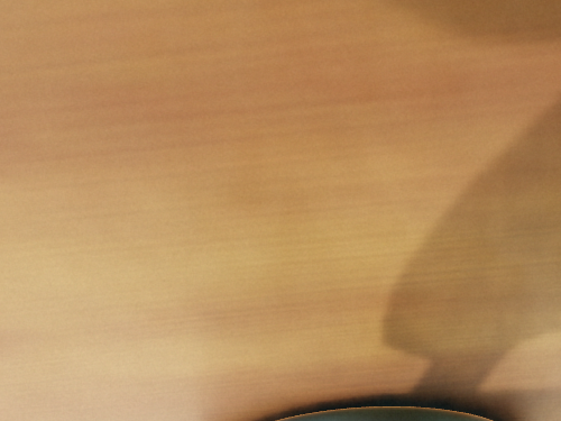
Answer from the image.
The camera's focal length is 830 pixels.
What's the range from the camera to the spot at pixel (401, 257)?
Around 12.6cm.
Give me the range from the camera to the spot at pixel (127, 318).
Around 13.9cm.
Could you estimate how much farther the spot at pixel (276, 331) is from the camera than the spot at pixel (452, 231)?
Around 2.5cm.
Which of the spot at pixel (164, 406) and the spot at pixel (534, 265) is the camera farther from?
The spot at pixel (164, 406).
Taking depth into account, what's the distance between the spot at pixel (127, 318) and the spot at pixel (534, 265)?
Around 6.6cm.
How far back from the lens is the spot at pixel (260, 235)?
Around 11.9cm.
Estimate the distance that separates the spot at pixel (276, 331) and the spot at pixel (452, 231).
Around 4.0cm.
